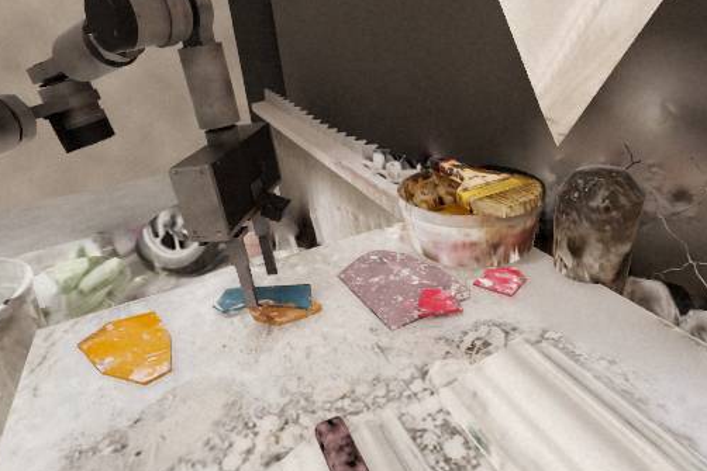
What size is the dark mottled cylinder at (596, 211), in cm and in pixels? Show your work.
Actual size ≈ 13.8 cm
Edge pixels: (582, 282), (607, 164)
Apparent size = √((607 - 582)² + (282 - 164)²) = 121 px
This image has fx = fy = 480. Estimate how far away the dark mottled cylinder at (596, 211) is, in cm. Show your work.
Depth = focal length × actual size / apparent size = 480 × 13.8 / 121 = 54.7 cm
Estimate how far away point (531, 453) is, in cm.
34.4
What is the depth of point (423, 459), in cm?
35.6
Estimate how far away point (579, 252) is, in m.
0.543
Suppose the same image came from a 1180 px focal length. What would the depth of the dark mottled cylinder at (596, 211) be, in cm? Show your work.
Depth = focal length × actual size / apparent size = 1180 × 13.8 / 121 = 134.6 cm
